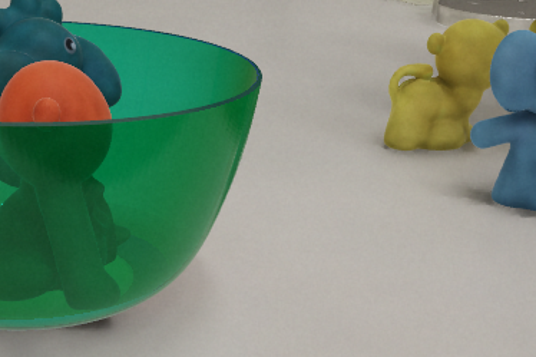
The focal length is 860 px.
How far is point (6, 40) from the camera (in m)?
0.321
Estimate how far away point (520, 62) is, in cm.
41.5
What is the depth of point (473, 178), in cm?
48.2
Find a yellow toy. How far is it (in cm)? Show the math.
Location: (465, 68)
Edges: (419, 148), (460, 20)
Apparent span = sqrt((460 - 419)**2 + (148 - 20)**2) = 134 px
Real span ~ 8.1 cm
Depth = focal length * real span / apparent span = 860 * 8.1 / 134 = 52.0 cm
